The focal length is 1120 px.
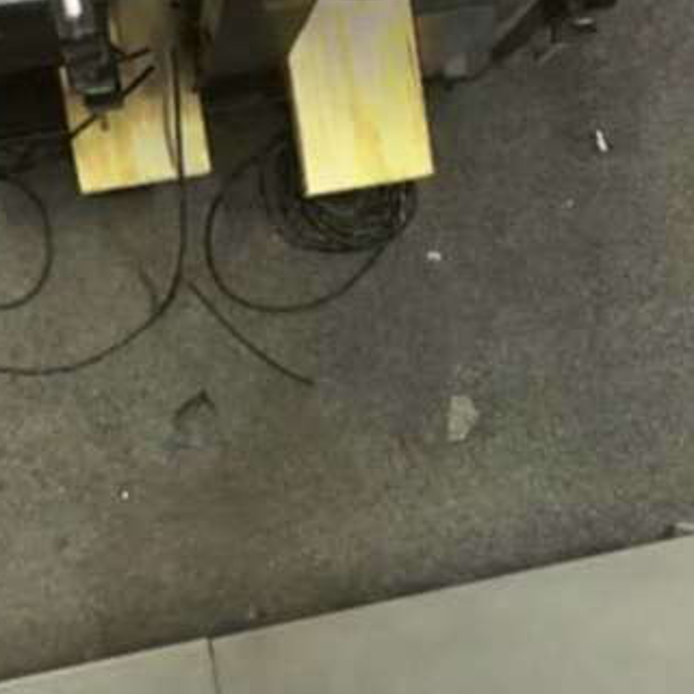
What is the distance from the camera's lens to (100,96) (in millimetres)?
589

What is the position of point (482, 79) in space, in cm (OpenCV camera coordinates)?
(15.3, -30.7, 133.8)

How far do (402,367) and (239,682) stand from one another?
0.445 meters

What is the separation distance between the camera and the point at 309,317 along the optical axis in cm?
131.6

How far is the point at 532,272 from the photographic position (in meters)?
1.359

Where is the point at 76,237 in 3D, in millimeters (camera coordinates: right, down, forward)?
(-310, -124, 1266)

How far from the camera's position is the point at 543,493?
4.510 feet

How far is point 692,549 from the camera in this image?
123.3 centimetres

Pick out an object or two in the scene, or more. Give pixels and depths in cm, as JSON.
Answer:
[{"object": "grey cabinet", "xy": [612, 658], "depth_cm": 96.7}]

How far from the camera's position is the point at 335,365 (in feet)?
4.343

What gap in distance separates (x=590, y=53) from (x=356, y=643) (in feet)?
2.414

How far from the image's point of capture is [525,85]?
53.05 inches

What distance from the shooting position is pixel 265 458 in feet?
4.312
